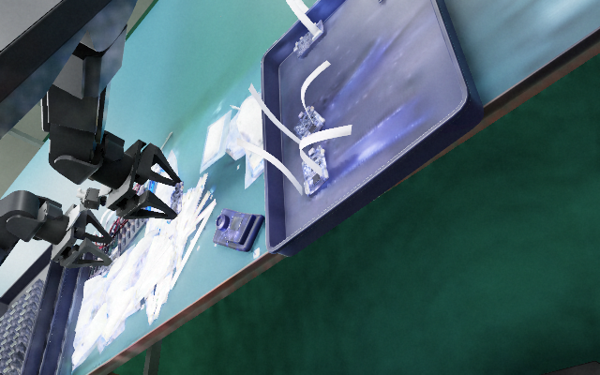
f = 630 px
Relative to the camera, the spot at pixel 358,23 sits at a depth of 86.7 centimetres.
Relative to the camera, the white packet seen at 209,150 sits at a depth of 108.6 centimetres.
Relative to the camera, the circuit board seen at 303,42 sits at a depth of 96.2 centimetres.
Relative to the camera, the spot at pixel 120,49 sits at a depth of 72.9 centimetres.
Relative to the camera, the spot at pixel 27,72 sits at a depth of 52.0 centimetres.
